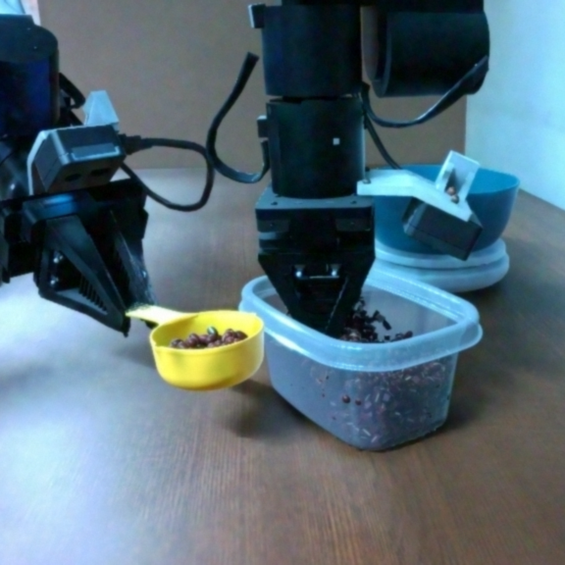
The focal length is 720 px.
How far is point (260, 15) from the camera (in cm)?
39.6
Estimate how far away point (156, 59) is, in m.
1.374
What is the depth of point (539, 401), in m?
0.496
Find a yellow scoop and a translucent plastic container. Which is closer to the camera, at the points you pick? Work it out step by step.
Yellow scoop: at (176, 364), depth ≈ 39.2 cm
Translucent plastic container: at (286, 356), depth ≈ 46.0 cm
Comparison: 39.2 < 46.0
Answer: yellow scoop
